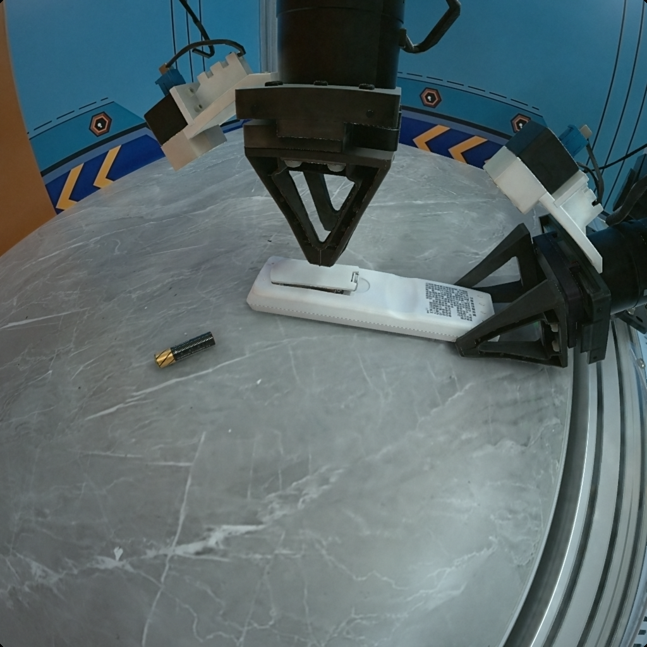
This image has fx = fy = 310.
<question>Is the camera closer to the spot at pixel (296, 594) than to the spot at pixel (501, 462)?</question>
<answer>Yes.</answer>
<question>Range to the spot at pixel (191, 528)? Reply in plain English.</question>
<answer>The spot at pixel (191, 528) lies at roughly 128 mm from the camera.</answer>
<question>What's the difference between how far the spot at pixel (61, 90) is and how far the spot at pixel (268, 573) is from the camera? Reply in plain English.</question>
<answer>The depth of the spot at pixel (61, 90) exceeds that of the spot at pixel (268, 573) by 163 mm.</answer>
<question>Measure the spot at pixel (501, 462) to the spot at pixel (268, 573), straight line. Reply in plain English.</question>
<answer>The 3D distance between the spot at pixel (501, 462) and the spot at pixel (268, 573) comes to 143 mm.</answer>
